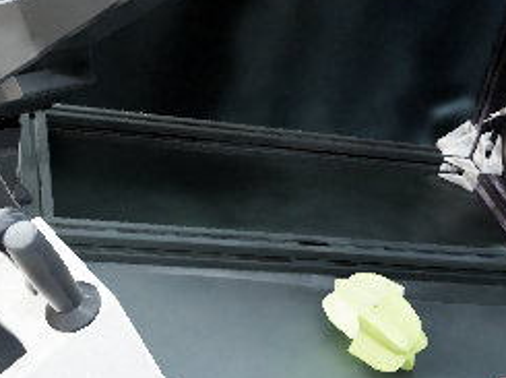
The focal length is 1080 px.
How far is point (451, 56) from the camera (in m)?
0.925
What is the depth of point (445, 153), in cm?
94.6
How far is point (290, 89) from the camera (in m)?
0.904
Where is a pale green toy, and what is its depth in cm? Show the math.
Position in the image: (383, 331)
Opposite edges: (349, 277), (409, 369)
Size in the image = sqrt((409 - 349)^2 + (369 - 277)^2) = 110 px
Real size ≈ 7.2 cm
Depth = focal length * real size / size in the image = 1080 * 7.2 / 110 = 70.7 cm
